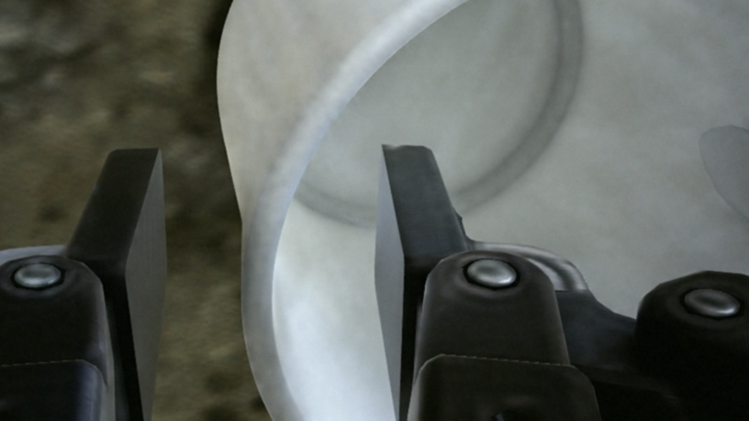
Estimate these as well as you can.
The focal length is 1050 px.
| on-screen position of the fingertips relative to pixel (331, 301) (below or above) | above |
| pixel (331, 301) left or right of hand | right |
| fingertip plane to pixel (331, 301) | 4 cm |
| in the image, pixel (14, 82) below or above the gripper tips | above |
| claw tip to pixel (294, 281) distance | 4 cm |
